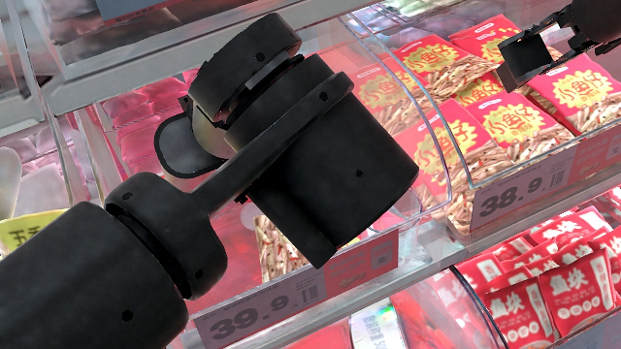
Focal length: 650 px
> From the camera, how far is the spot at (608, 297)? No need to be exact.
26 inches from the camera.
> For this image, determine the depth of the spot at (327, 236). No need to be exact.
About 11 inches from the camera.
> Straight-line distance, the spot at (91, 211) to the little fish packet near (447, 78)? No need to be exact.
My estimate is 20 inches.
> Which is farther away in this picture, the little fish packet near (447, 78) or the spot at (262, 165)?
My answer is the little fish packet near (447, 78).
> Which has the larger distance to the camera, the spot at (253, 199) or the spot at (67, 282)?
The farther one is the spot at (253, 199).
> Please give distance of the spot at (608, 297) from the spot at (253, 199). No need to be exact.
They're about 20 inches apart.
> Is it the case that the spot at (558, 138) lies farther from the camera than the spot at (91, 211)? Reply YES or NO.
YES
